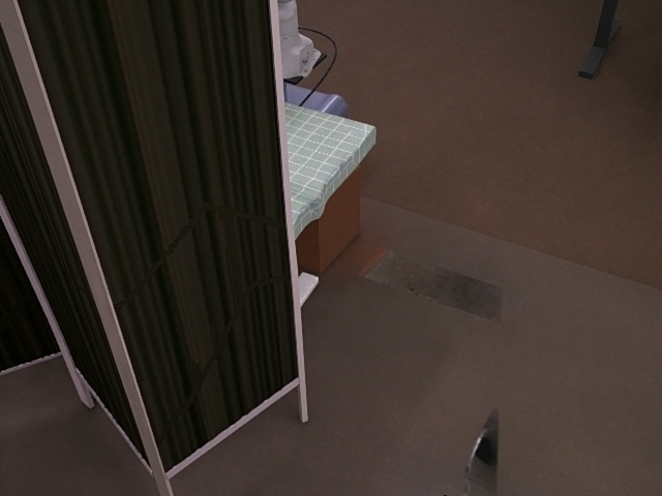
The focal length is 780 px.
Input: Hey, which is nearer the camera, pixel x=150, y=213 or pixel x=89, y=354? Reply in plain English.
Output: Pretty sure it's pixel x=150, y=213.
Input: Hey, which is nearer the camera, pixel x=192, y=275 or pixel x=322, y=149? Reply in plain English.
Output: Pretty sure it's pixel x=192, y=275.
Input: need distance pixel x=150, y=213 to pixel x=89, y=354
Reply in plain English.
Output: Just about 63 centimeters.
